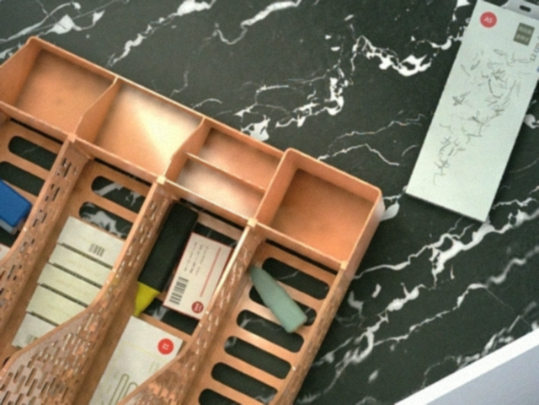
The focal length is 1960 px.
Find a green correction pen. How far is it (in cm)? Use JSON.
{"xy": [274, 294], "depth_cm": 160.8}
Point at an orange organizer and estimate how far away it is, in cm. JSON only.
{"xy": [211, 164], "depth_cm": 158.5}
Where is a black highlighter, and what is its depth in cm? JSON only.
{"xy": [162, 258], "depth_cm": 162.1}
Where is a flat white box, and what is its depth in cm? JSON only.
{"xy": [491, 79], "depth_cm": 162.4}
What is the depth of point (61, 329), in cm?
146.1
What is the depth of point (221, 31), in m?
1.663
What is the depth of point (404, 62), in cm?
164.4
